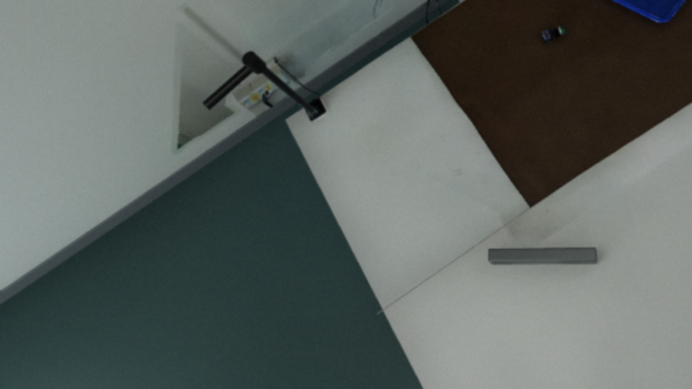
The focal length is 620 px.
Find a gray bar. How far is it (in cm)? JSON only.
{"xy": [508, 259], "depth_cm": 186.5}
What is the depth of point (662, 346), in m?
1.72
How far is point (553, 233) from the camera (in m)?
1.91
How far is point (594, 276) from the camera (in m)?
1.83
